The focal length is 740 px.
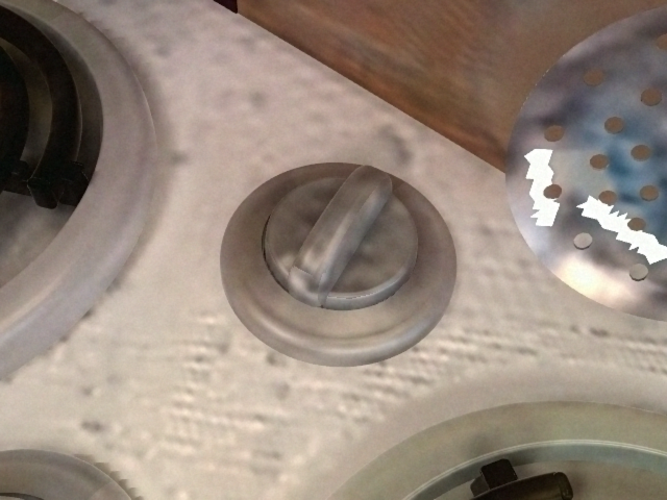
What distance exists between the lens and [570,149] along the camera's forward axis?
4.24 inches

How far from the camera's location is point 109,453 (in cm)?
14.4

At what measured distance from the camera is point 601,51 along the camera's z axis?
0.316 feet

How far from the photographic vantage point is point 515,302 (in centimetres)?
16.7

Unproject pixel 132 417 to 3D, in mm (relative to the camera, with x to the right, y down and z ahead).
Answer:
(-40, 34, 148)

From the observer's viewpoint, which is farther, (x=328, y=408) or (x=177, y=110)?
(x=177, y=110)

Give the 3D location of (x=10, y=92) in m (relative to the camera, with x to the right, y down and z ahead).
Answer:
(-0.075, -0.037, 0.171)

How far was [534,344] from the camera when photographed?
6.36 inches

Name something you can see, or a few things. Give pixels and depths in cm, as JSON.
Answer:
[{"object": "stove knob", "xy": [340, 254], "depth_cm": 15.2}, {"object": "hanging strainer ladle", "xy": [594, 263], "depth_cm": 11.6}]

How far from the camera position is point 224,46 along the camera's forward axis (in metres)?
0.212

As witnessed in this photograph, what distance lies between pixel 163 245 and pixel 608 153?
0.104m

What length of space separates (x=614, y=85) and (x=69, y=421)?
0.383 feet

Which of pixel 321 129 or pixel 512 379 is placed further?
pixel 321 129

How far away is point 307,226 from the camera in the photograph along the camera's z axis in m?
0.163

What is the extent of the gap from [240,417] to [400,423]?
0.033 m

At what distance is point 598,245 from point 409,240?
5.4 cm

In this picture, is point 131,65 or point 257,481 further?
point 131,65

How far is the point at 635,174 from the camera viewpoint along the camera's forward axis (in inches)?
4.21
